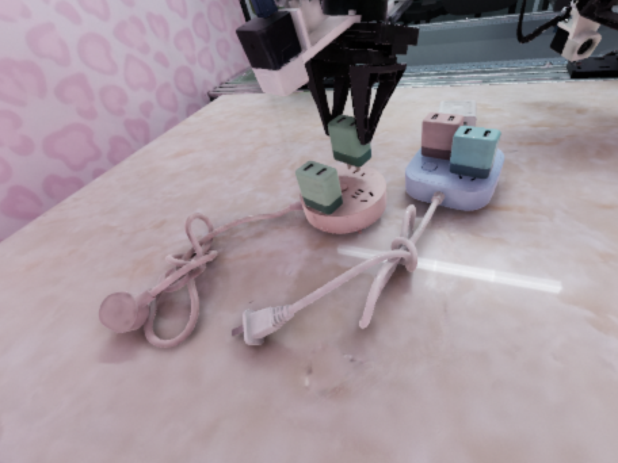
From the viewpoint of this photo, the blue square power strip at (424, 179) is 312 mm away.
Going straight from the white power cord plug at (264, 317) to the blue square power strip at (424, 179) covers 219 mm.
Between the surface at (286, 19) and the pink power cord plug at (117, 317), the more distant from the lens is the pink power cord plug at (117, 317).
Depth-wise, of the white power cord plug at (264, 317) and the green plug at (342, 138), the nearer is the white power cord plug.
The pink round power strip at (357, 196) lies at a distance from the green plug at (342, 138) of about 64 mm.
